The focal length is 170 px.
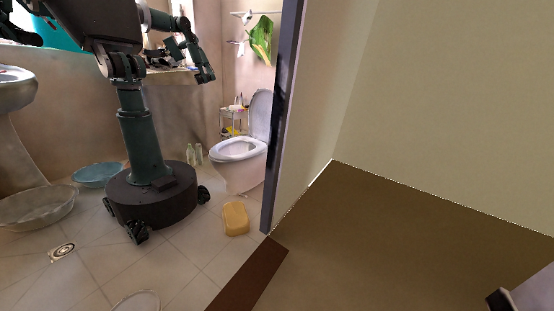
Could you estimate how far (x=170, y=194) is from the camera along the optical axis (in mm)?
995

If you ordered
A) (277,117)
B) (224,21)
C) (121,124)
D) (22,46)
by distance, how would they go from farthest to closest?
(224,21) > (22,46) > (121,124) > (277,117)

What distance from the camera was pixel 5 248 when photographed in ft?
2.882

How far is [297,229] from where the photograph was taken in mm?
1203

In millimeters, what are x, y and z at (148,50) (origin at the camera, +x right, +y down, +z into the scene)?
(-949, -773, 1263)

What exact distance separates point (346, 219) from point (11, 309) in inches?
68.66

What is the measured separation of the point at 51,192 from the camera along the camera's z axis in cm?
114.3

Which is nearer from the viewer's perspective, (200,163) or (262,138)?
(262,138)

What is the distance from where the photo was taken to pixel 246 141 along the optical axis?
4.838 feet

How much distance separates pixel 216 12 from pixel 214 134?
113.9 centimetres

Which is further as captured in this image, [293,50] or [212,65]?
[212,65]

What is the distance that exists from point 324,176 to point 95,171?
2083 mm

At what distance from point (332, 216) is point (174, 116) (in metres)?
1.577

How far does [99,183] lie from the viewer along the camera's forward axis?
1.293m

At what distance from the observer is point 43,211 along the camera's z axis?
1086 millimetres

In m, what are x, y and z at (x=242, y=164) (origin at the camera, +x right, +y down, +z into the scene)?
(-0.252, 0.065, 1.233)

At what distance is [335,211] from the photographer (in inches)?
55.40

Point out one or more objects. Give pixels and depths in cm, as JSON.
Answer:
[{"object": "storage cart", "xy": [226, 114], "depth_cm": 155.8}, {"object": "yellow stool", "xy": [237, 227], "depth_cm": 108.8}, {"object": "translucent basin", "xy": [22, 205], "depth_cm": 105.8}, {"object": "white toilet", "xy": [242, 168], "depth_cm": 127.7}]
